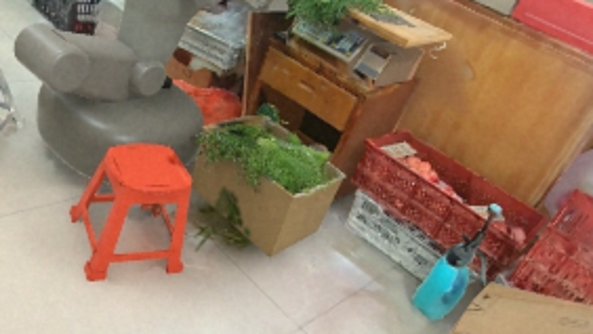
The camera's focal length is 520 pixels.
Depth check: which is nearer the camera, pixel (89, 154) or the white plastic crate located at (423, 255)? Tell me briefly. Pixel (89, 154), it seems.
If I'm looking through this camera, how far away is the blue spray bottle located at (444, 299)? Answer in a sentence. The depth is 1.79 metres.
How far does the camera sit from pixel (522, 215)? Answer in a sentence. The camera is 2.06 metres from pixel (522, 215).
Work out how far the wooden board located at (411, 36) is from the camera's viewpoint. Tell me briefly. Depth: 1.77 metres.
